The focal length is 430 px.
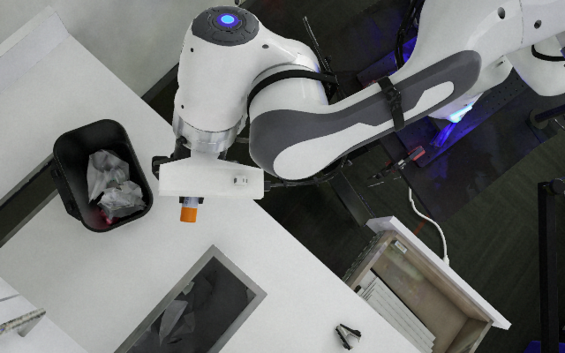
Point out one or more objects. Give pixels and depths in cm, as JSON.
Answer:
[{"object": "crumpled waste paper", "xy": [110, 164], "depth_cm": 85.6}, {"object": "open drawer", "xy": [420, 281], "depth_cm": 119.5}, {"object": "white crumpled paper", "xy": [122, 203], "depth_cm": 82.9}]

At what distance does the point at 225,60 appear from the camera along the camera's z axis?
44.8 cm

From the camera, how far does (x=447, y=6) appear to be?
43.8cm

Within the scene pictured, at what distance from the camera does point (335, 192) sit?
185.9 cm

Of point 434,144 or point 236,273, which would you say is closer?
point 236,273

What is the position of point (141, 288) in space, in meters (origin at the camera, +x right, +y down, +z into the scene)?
(-0.296, 0.235, 0.902)

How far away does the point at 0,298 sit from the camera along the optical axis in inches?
15.98

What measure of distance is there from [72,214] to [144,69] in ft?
2.96

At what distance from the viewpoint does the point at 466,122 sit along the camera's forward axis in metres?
1.19

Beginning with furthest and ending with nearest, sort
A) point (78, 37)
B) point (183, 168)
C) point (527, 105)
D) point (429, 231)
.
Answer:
1. point (429, 231)
2. point (527, 105)
3. point (78, 37)
4. point (183, 168)

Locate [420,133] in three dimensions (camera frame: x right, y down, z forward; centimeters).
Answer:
(37.3, -11.5, 115.7)

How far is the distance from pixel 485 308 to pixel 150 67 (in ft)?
4.34

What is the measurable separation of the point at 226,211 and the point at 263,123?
53.1 cm

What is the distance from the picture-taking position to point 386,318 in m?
1.14

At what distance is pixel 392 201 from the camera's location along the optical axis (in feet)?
6.49

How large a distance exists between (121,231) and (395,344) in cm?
66.9

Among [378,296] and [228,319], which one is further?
[228,319]

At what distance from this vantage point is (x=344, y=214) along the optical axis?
1922 millimetres
